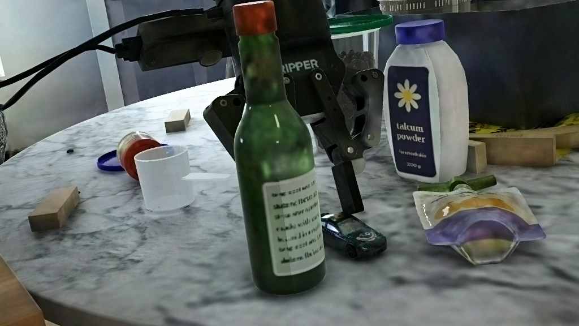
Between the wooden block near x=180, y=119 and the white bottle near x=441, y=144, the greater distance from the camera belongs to the wooden block.
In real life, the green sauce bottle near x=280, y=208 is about 16 cm long.
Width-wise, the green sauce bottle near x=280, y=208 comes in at 5 cm.
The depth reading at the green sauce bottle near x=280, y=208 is 42 cm.
